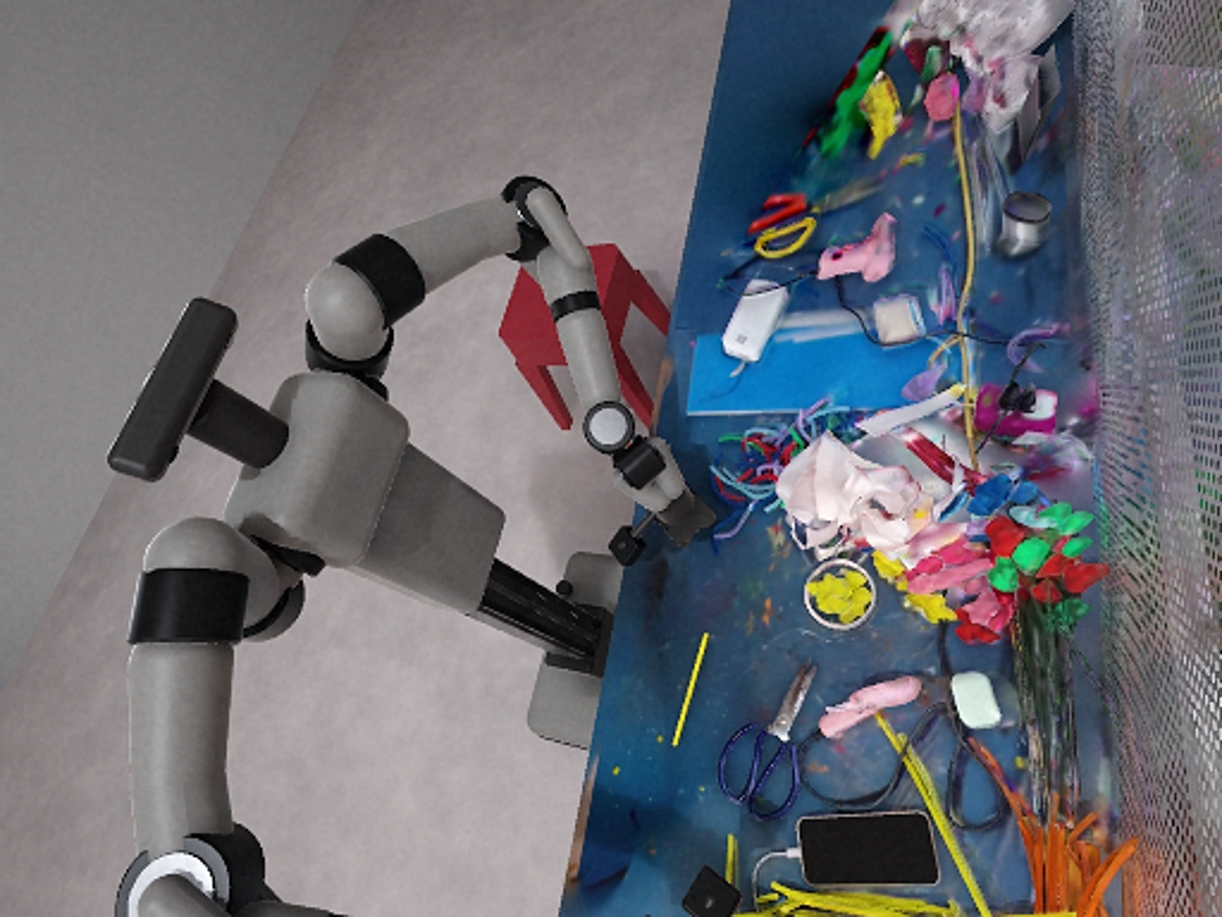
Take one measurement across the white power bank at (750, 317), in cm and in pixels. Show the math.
Real size: about 7.5 cm
Endpoints: (735, 311), (777, 328)
Size in the image = sqrt((777 - 735)^2 + (328 - 311)^2) = 45 px
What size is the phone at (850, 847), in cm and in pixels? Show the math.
Real size: about 14.6 cm
Endpoints: (800, 847), (934, 847)
Size in the image = 934 - 800 = 134 px
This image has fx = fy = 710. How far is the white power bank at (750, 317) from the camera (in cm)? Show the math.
Distance from the camera = focal length * real size / size in the image = 710 * 7.5 / 45 = 118.3 cm
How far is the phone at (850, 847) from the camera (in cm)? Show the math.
Distance from the camera = focal length * real size / size in the image = 710 * 14.6 / 134 = 77.4 cm
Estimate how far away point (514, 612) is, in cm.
133.9
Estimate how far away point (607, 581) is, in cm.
181.8
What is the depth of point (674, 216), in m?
2.535
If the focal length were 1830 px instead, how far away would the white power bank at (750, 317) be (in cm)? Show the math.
Distance from the camera = focal length * real size / size in the image = 1830 * 7.5 / 45 = 305.0 cm
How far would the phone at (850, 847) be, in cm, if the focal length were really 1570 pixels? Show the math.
Distance from the camera = focal length * real size / size in the image = 1570 * 14.6 / 134 = 171.1 cm
